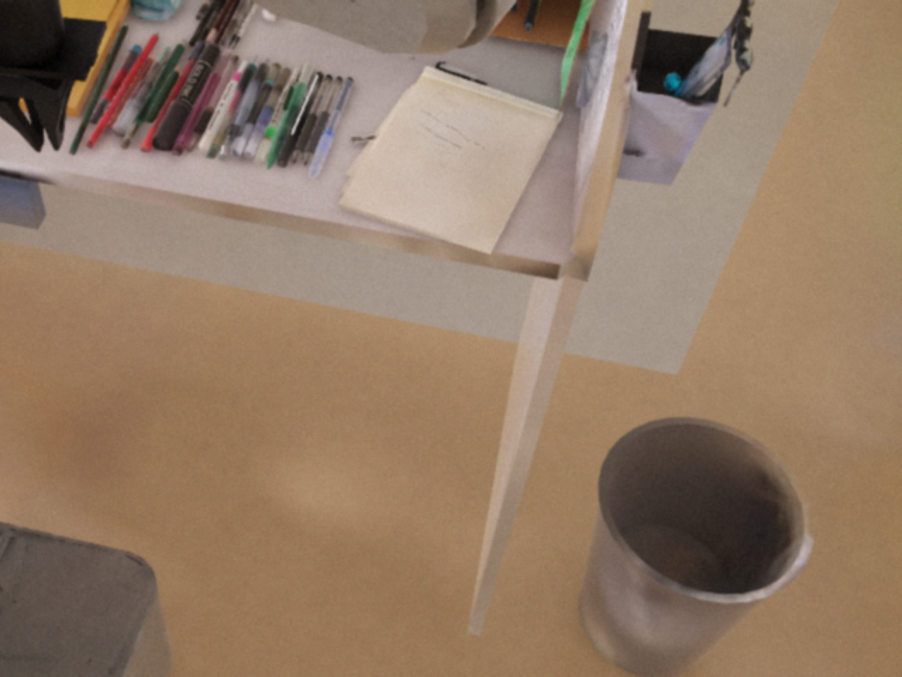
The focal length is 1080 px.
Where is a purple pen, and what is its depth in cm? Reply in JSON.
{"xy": [176, 150], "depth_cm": 90.8}
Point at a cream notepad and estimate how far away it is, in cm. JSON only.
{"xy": [472, 145], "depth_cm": 92.9}
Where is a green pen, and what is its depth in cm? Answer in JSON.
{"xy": [291, 106], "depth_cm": 94.6}
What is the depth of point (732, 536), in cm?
137.1
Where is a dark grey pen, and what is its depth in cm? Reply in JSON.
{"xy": [306, 129], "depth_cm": 92.8}
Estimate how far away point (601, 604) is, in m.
1.33
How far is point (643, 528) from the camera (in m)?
1.43
